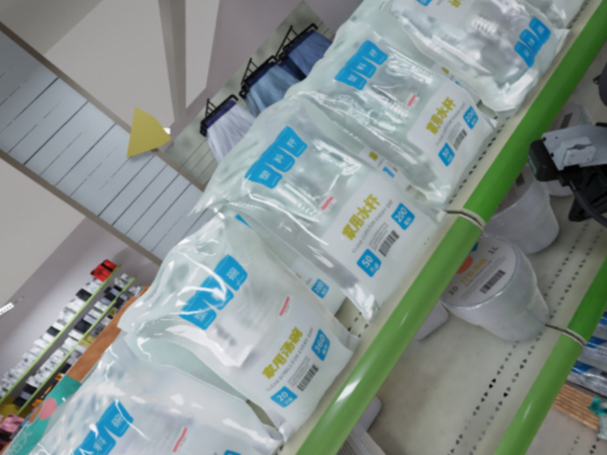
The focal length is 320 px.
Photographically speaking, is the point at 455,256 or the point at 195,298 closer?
the point at 195,298

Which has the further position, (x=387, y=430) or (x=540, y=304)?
(x=387, y=430)

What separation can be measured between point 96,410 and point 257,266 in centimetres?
22.8

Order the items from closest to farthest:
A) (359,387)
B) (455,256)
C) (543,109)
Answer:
(359,387) < (455,256) < (543,109)

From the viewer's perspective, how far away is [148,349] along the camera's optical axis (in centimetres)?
46.4

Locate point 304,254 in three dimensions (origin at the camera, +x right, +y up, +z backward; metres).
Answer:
(0.001, -0.032, -0.369)

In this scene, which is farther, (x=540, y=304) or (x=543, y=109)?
(x=540, y=304)

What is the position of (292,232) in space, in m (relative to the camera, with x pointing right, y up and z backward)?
(-0.013, -0.007, -0.368)

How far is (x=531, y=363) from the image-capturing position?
0.477m

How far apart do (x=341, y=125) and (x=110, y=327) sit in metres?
0.635

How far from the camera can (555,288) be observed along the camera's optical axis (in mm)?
523

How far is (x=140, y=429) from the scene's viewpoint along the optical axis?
1.064 feet

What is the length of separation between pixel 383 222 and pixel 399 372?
1.434 ft

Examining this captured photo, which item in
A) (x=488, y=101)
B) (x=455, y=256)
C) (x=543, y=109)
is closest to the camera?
(x=455, y=256)

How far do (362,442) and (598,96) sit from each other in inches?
35.67

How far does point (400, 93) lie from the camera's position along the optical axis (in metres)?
0.423

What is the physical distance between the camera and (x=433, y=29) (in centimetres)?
42.6

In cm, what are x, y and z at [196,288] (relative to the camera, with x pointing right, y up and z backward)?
(-10.3, -5.9, -30.7)

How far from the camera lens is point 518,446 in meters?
0.433

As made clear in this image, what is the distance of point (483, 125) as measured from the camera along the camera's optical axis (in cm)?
43.5

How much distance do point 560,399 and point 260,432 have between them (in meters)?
0.634

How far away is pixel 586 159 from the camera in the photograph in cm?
28.7

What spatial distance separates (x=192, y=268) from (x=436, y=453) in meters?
0.487
